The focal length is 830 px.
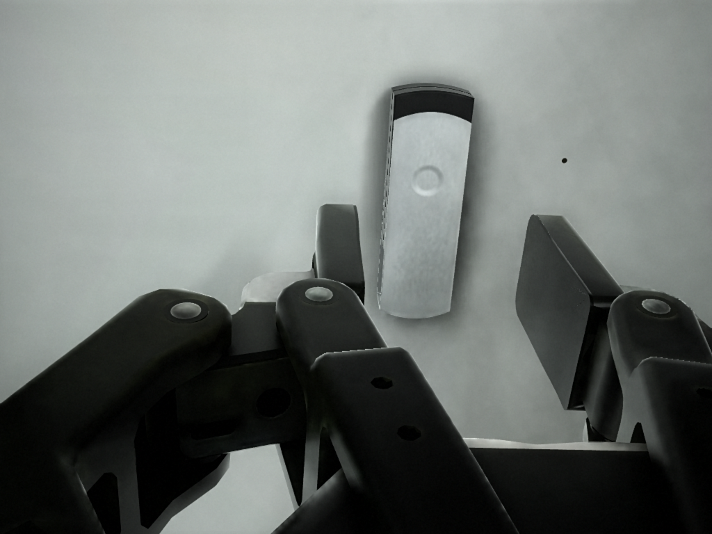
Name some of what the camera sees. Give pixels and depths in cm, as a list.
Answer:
- small grey usb stick (411, 226): 18.9 cm

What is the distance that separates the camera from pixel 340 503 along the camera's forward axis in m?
0.084

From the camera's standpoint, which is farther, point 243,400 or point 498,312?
point 498,312

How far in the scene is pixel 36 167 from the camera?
18.9 centimetres

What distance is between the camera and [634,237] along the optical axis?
0.205 m

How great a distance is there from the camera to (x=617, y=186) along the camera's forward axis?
199mm

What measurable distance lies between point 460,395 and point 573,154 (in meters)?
0.070

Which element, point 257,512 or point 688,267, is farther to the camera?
point 257,512

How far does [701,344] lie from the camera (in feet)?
0.374

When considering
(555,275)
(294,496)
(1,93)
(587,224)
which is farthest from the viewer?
(587,224)

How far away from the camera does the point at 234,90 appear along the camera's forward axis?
0.184 metres

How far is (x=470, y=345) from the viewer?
215 mm

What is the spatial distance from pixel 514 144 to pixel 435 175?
2.2cm

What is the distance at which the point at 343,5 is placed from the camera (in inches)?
6.99

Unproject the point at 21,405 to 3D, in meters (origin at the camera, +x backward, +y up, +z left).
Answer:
(-0.090, -0.015, 0.036)

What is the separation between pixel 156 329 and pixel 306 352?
20mm

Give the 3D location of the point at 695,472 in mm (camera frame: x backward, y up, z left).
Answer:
(-81, -20, -33)

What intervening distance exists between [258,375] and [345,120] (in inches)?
3.51
